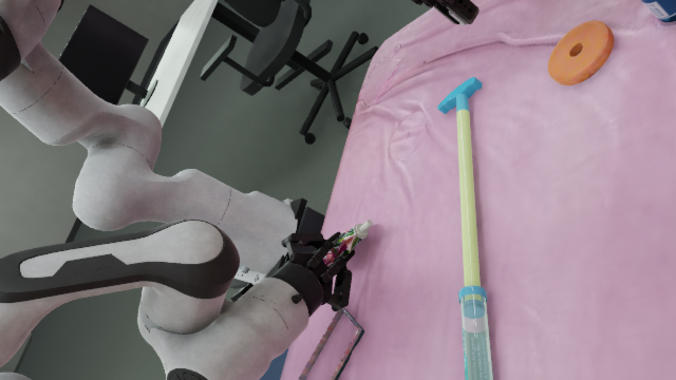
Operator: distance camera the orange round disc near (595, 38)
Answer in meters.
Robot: 0.77 m or so.
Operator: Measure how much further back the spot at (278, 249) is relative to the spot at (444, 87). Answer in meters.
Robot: The spot at (278, 249) is farther by 0.17 m.
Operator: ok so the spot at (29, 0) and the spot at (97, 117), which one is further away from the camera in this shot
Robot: The spot at (97, 117) is the more distant one.
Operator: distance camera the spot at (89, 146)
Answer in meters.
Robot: It's 1.11 m away.
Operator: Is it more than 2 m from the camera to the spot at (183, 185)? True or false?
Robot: False.
